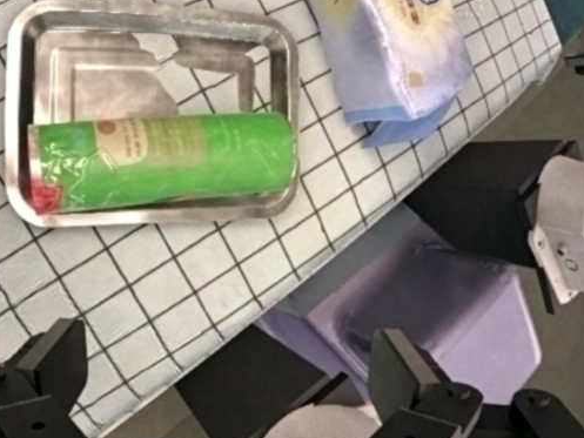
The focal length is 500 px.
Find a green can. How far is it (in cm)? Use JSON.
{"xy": [78, 177], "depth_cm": 33.4}
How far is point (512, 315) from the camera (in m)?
0.57
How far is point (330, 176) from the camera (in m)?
0.48
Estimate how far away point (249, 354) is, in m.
0.63
